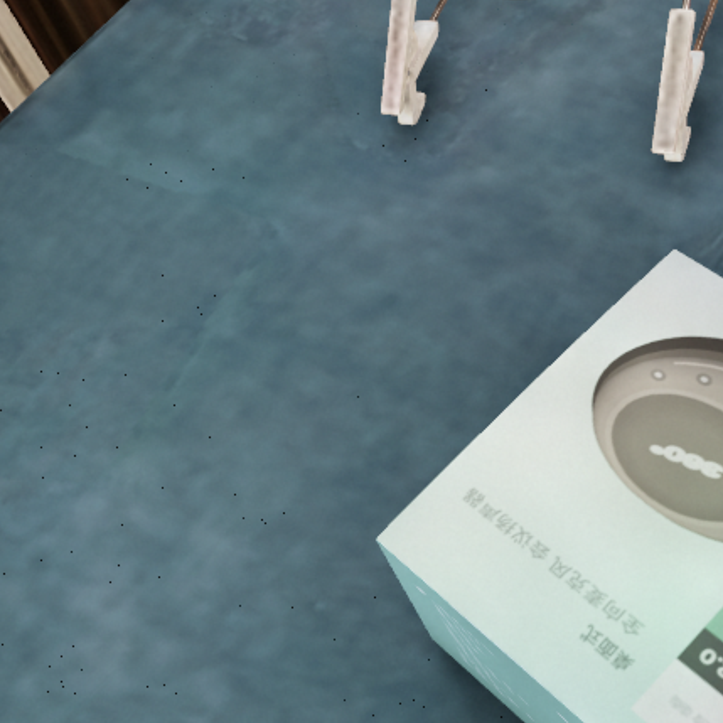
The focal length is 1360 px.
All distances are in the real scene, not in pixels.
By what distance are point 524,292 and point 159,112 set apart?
259 millimetres

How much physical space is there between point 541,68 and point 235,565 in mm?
312

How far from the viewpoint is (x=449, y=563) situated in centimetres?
47.4

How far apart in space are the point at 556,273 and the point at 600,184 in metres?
0.06

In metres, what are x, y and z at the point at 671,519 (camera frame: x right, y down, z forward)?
(0.105, 0.054, 0.459)

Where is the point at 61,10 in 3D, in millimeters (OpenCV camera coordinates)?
(-259, -303, 1193)

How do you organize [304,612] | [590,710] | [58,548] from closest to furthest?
[590,710] → [304,612] → [58,548]

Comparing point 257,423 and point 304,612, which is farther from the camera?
point 257,423

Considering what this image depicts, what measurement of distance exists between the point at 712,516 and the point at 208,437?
10.75 inches

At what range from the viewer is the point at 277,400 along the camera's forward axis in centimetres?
65.1

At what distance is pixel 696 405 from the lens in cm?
48.1

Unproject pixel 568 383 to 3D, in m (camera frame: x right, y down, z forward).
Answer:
(0.076, 0.008, 0.499)

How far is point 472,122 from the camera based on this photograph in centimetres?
71.6

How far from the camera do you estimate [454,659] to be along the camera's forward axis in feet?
1.83

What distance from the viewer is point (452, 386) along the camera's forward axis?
0.63 meters

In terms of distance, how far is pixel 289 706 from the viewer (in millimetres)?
564

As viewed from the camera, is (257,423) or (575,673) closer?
(575,673)

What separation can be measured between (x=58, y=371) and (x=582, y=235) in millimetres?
272

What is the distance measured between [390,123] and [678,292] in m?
0.26

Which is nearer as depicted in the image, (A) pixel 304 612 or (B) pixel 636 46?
(A) pixel 304 612

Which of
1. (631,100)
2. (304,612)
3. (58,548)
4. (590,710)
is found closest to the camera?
(590,710)

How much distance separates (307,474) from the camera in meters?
0.62

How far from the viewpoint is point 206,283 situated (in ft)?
2.31
